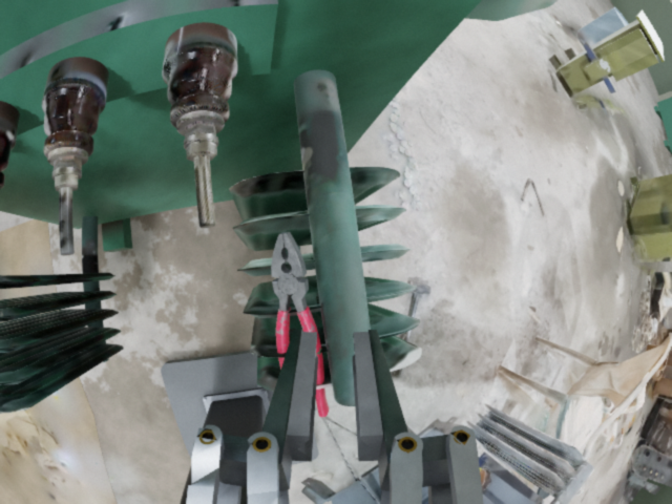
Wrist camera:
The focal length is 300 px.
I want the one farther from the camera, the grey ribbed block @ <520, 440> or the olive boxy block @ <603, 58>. the olive boxy block
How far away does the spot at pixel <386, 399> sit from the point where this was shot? About 10.4cm from the camera.
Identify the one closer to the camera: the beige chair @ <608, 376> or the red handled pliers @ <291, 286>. That would be the red handled pliers.
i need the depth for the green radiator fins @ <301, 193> 35.4cm, roughly.
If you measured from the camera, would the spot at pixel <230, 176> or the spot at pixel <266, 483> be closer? Should be the spot at pixel <266, 483>.
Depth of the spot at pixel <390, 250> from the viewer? Looks like 31.0cm.
